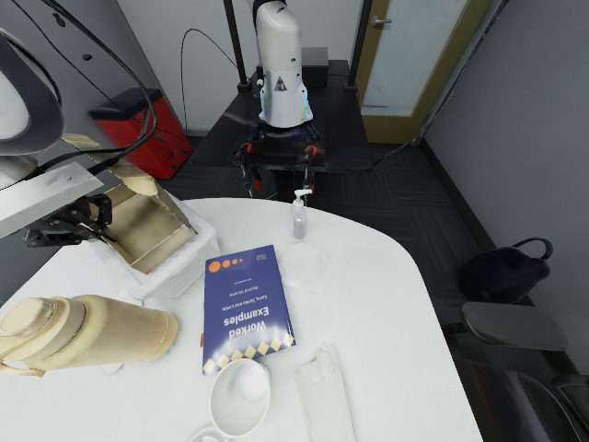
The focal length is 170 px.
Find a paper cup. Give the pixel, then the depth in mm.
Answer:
(243, 382), 346 mm

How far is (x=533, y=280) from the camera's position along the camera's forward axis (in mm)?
811

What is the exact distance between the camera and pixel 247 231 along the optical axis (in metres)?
0.564

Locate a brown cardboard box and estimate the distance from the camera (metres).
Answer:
(142, 222), 0.432 metres

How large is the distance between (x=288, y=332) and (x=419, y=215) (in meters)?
1.624

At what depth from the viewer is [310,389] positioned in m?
0.338

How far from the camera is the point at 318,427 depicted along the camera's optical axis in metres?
0.307

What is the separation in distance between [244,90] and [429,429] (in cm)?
129.3

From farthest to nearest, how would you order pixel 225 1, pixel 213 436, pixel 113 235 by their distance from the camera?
pixel 225 1 → pixel 113 235 → pixel 213 436

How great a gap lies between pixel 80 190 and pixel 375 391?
606 mm

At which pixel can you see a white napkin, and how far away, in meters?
(303, 273), 0.481 meters

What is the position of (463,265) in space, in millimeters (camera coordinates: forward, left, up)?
(1114, -1088, -288)

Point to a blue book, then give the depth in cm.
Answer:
(231, 308), 39.1 cm

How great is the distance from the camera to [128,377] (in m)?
0.359

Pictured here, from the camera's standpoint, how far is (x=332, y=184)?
1.752 meters

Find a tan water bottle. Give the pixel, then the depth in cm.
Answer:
(124,331), 27.5 cm

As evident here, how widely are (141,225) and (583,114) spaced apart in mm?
1951

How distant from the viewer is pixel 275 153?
55.6 cm

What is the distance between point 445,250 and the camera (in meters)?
1.315

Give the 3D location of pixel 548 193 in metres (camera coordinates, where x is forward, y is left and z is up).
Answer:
(0.970, -1.427, 0.152)

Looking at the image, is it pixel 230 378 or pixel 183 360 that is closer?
pixel 230 378

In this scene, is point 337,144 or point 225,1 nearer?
point 337,144
